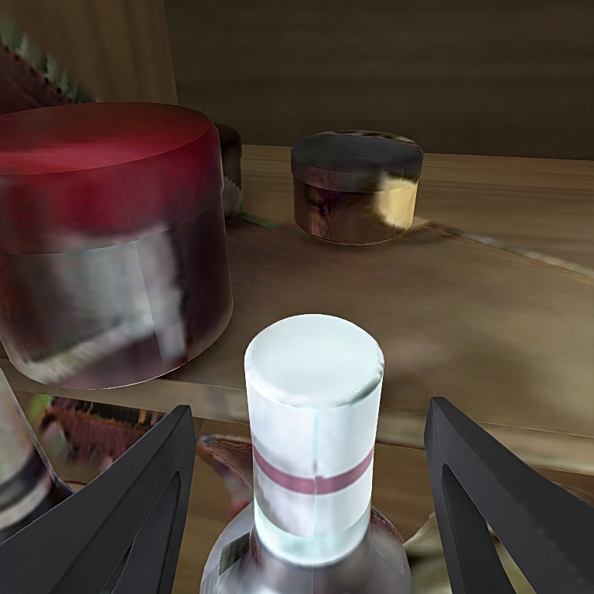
For the log: distance between the spot at <295, 473> and the red-lidded tub at <145, 213>? Reply in plain English.
=> Roughly 68 mm in a straight line.
Which of these two is further from the camera: the spot at <148, 261>, the small round jar at <359, 180>? Reply in plain English.
=> The small round jar at <359, 180> is the more distant one.
Does the spot at <19, 439> appear deeper in the image than the spot at <295, 473>? (Y/N)
=> Y
Is the gap between the camera and the red-lidded tub at <145, 213> smaller than 250 mm? (Y/N)
=> Y
From this vantage point, how far off is the spot at <116, 588>? Reply in plain English.
=> Close to 91 mm.
Give an estimate of the distance between the small round jar at <359, 180> and the spot at <544, 517>. Reply in plain English.
=> Around 148 mm.
The spot at <544, 517>: more than 30 mm from the lens or not? (Y/N)
=> Y
